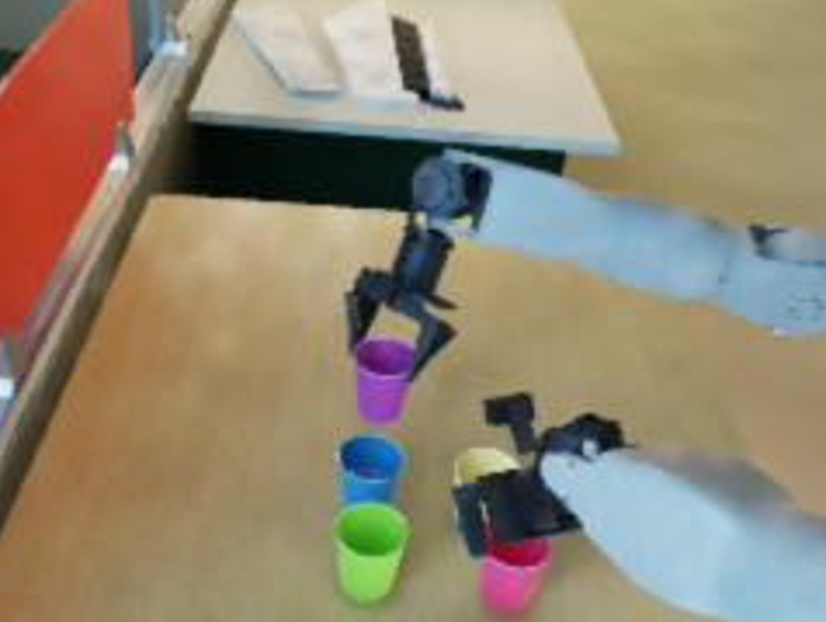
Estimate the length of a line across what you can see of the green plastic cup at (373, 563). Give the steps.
Physical size ≈ 9.9 cm
Opposite edges: (373, 503), (373, 600)
Apparent size = 600 - 503 = 97 px
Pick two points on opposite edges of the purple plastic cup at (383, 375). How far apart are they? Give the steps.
Physical size ≈ 10.4 cm
Opposite edges: (383, 337), (383, 423)
Apparent size = 423 - 337 = 86 px
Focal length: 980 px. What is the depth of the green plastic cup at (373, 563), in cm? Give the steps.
Distance = focal length × physical size / apparent size = 980 × 9.9 / 97 = 100.0 cm
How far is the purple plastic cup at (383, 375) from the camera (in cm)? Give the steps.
Distance = focal length × physical size / apparent size = 980 × 10.4 / 86 = 118.5 cm
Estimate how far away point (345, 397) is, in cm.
132.2
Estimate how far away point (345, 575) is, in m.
1.03
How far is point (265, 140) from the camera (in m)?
2.08
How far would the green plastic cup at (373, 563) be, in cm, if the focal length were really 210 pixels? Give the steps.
Distance = focal length × physical size / apparent size = 210 × 9.9 / 97 = 21.4 cm
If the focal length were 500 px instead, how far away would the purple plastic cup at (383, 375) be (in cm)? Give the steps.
Distance = focal length × physical size / apparent size = 500 × 10.4 / 86 = 60.5 cm
